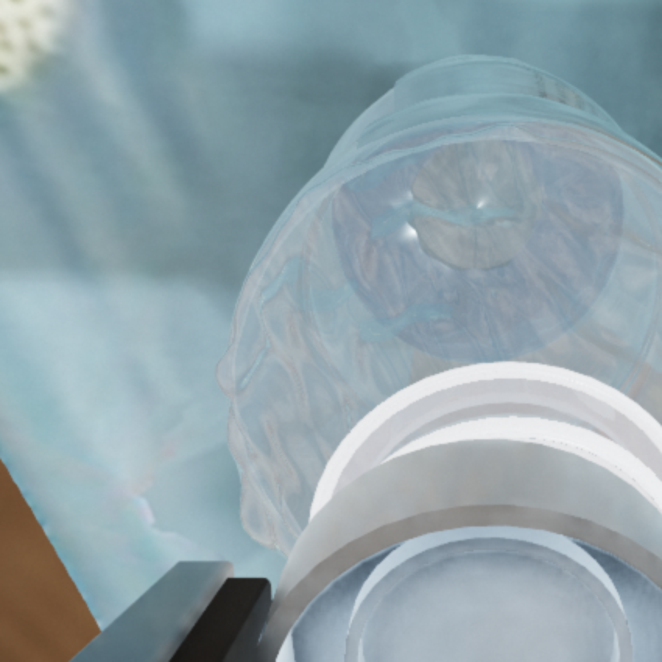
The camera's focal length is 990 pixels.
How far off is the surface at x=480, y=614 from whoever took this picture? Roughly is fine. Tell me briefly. Roughly 7 centimeters.
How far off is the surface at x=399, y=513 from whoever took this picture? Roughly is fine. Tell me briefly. It's 6 centimeters away.
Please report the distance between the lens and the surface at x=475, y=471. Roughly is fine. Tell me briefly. Close to 7 centimeters.
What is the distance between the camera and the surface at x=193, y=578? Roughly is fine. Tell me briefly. The camera is 7 centimeters from the surface at x=193, y=578.
